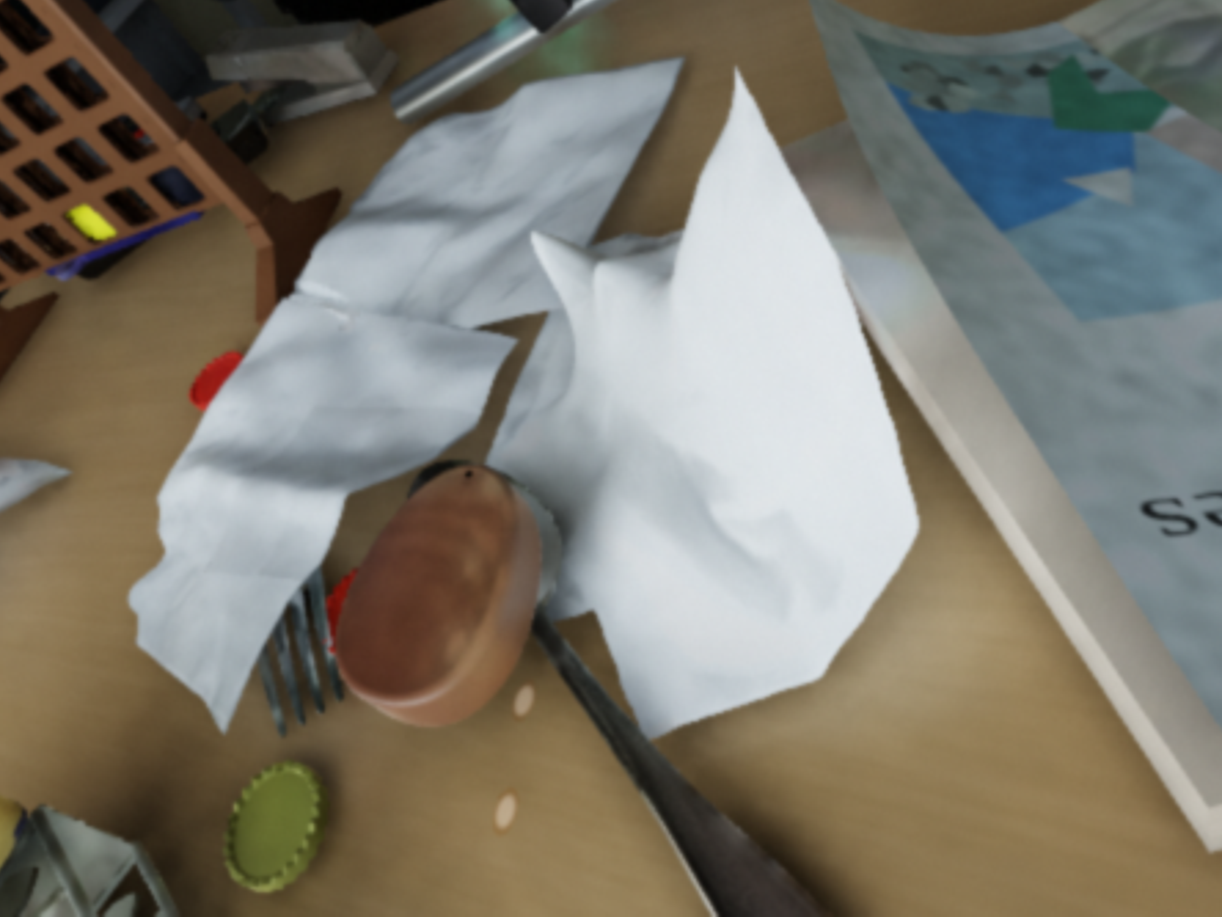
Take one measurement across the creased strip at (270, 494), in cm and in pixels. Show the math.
Real span ≈ 15.9 cm
Edge pixels: (145, 649), (413, 319)
Span in the image = √((413 - 145)² + (649 - 319)²) = 425 px
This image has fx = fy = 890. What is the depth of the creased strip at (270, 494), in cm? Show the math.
Distance = focal length × real span / span in the image = 890 × 15.9 / 425 = 33.3 cm
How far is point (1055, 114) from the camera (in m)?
0.230
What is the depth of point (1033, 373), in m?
0.168
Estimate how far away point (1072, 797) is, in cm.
16.5
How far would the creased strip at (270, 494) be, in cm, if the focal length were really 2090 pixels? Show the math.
Distance = focal length × real span / span in the image = 2090 × 15.9 / 425 = 78.2 cm
